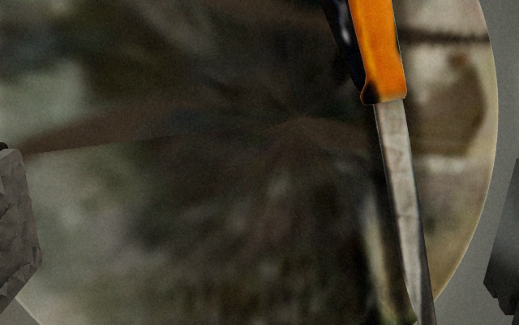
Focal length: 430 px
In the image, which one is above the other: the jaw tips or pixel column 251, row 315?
The jaw tips
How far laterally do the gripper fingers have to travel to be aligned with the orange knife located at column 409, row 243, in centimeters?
Right 5.6 centimeters
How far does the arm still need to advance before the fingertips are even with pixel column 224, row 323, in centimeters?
5.5 centimeters
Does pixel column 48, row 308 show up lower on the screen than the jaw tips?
Yes
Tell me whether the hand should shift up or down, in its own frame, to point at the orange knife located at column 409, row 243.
Down
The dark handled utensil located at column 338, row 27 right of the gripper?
Yes
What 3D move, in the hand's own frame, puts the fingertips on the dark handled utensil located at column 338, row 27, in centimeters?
Right 2.6 centimeters, up 2.0 centimeters and forward 11.2 centimeters
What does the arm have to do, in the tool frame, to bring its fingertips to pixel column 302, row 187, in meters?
Right 0.012 meters, down 0.035 meters and forward 0.085 meters
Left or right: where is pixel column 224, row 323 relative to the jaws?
Left
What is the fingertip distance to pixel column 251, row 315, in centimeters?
9.7 centimeters
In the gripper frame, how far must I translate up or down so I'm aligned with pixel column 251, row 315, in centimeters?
Down 7.5 centimeters
